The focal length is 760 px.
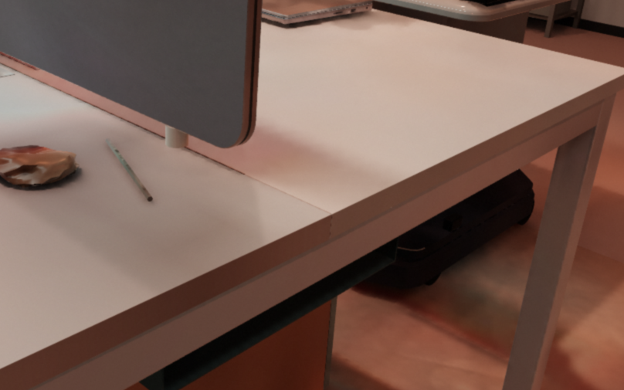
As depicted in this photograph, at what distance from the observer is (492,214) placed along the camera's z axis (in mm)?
2107

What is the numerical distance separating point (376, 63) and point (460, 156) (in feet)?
1.057

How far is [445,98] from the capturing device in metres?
0.959

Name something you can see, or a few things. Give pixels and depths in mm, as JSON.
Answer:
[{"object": "closed laptop", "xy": [299, 6], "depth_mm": 1286}]

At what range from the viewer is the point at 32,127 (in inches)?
30.52

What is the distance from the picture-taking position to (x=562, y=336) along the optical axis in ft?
5.969

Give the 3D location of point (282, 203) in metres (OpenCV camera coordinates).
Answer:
(-0.026, 0.007, 0.661)

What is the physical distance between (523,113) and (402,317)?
3.252 feet

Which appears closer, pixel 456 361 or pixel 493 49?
pixel 493 49

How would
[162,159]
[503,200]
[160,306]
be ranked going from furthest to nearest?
[503,200], [162,159], [160,306]

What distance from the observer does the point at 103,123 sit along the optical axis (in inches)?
31.55

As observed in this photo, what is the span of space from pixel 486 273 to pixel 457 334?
31.3 centimetres

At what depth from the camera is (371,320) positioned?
181.6 cm

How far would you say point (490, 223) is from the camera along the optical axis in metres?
2.098

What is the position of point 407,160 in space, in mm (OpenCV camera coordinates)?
(96, -35, 769)

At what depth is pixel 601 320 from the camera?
1.892m

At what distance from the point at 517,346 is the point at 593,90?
48.9 cm

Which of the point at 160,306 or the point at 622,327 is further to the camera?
the point at 622,327
